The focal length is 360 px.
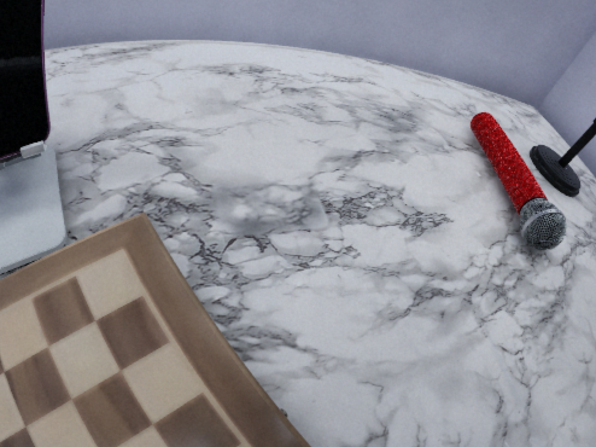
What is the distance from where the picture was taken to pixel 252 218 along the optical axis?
0.886 feet

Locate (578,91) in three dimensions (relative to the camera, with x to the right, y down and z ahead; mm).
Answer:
(642, -341, 642)

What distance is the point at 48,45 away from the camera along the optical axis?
0.366 m

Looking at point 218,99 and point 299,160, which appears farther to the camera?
point 218,99

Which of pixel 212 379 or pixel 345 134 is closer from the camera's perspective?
pixel 212 379

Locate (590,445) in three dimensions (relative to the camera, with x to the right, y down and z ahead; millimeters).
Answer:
(253, 190, 200)

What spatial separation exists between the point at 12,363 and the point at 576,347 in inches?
17.55

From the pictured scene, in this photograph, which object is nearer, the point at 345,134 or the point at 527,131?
the point at 345,134

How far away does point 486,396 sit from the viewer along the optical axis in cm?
21.6

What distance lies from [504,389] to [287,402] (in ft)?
0.553

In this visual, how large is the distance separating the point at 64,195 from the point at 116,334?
5.40 inches

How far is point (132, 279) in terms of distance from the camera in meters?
0.187

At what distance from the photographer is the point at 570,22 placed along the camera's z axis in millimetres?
541

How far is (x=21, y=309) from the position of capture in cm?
15.6

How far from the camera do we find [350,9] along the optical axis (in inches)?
18.58

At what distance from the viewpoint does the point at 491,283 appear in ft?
0.959

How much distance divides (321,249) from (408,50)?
460mm
